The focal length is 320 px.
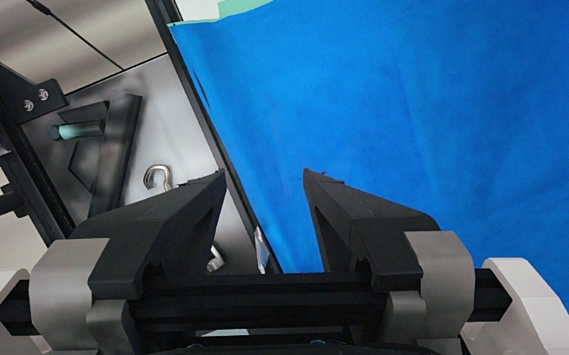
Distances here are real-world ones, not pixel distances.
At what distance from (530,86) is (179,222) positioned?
12.71 inches

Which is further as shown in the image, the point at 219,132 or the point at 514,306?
the point at 219,132

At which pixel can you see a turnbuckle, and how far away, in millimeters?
[147, 185], 283 millimeters

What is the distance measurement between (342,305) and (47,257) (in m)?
0.074

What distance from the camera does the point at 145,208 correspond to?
0.100 metres

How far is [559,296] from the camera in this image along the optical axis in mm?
319

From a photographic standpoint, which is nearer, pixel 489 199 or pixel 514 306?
pixel 514 306

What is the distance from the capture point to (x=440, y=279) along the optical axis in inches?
2.98

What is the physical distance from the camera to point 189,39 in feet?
0.812

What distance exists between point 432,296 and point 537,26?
30.9cm

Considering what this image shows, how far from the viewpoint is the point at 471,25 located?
0.269 m

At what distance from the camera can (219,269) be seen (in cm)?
30.8

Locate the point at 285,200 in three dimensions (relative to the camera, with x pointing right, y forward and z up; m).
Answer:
(0.001, 0.286, -0.021)

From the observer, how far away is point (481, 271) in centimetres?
8.8

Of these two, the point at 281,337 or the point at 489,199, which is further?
the point at 489,199

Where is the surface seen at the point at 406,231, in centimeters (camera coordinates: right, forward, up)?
(3.4, 8.7, -1.5)

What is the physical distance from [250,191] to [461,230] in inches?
8.10

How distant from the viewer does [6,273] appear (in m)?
0.082
